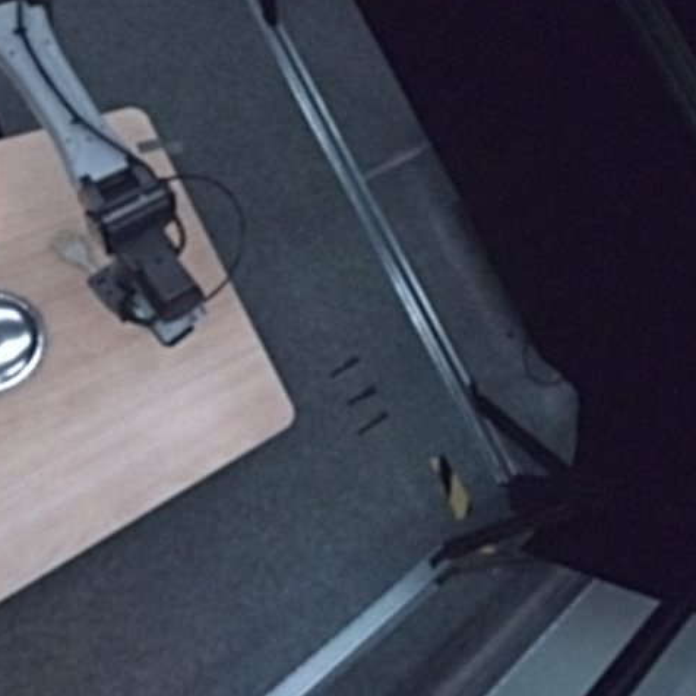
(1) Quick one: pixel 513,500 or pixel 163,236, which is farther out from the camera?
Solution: pixel 513,500
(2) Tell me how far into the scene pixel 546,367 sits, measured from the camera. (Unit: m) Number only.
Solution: 1.93
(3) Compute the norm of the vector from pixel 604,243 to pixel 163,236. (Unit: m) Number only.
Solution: 1.23
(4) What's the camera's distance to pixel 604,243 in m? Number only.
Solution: 1.44
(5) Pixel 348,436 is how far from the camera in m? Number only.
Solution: 1.63
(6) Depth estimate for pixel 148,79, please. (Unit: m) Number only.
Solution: 1.53
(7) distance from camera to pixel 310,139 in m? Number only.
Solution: 1.71
